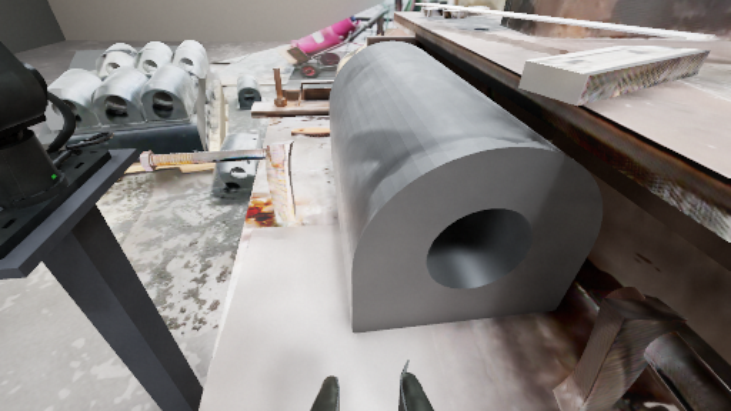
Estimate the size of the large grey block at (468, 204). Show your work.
Real size ≈ 20.3 cm
Edges: (454, 73), (482, 318)
Size in pixels = √((482 − 454)² + (318 − 73)²) = 247 px
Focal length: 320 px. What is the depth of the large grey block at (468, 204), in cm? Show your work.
Depth = focal length × real size / size in pixels = 320 × 20.3 / 247 = 26.3 cm
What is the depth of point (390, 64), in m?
0.325
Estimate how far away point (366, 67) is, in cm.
35.1
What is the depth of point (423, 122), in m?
0.210
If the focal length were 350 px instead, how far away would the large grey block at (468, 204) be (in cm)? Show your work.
Depth = focal length × real size / size in pixels = 350 × 20.3 / 247 = 28.8 cm
